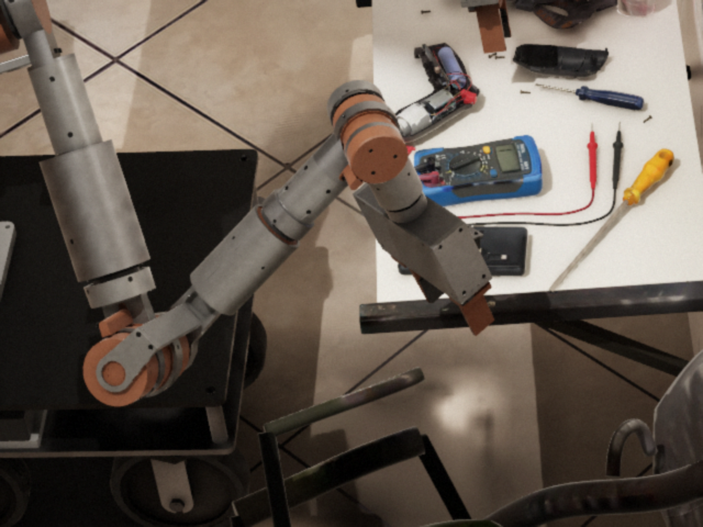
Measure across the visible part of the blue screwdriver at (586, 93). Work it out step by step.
Real span ~ 13.6 cm
Endpoints: (536, 84), (643, 104)
Span in the image = sqrt((643 - 536)**2 + (104 - 84)**2) = 109 px
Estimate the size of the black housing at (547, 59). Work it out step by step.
Real span ~ 11.1 cm
Endpoints: (513, 58), (604, 63)
Span in the image = sqrt((604 - 513)**2 + (63 - 58)**2) = 91 px
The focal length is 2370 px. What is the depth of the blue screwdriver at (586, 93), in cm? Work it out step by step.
Distance from the camera = focal length * real span / span in the image = 2370 * 13.6 / 109 = 295.7 cm
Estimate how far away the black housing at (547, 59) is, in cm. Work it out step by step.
Distance from the camera = focal length * real span / span in the image = 2370 * 11.1 / 91 = 289.1 cm
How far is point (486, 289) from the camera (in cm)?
239.4
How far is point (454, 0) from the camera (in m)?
3.021
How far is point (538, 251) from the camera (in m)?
2.681
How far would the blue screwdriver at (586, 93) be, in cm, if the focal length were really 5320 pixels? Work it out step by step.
Distance from the camera = focal length * real span / span in the image = 5320 * 13.6 / 109 = 663.8 cm
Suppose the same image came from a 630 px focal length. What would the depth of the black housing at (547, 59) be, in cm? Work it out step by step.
Distance from the camera = focal length * real span / span in the image = 630 * 11.1 / 91 = 76.8 cm
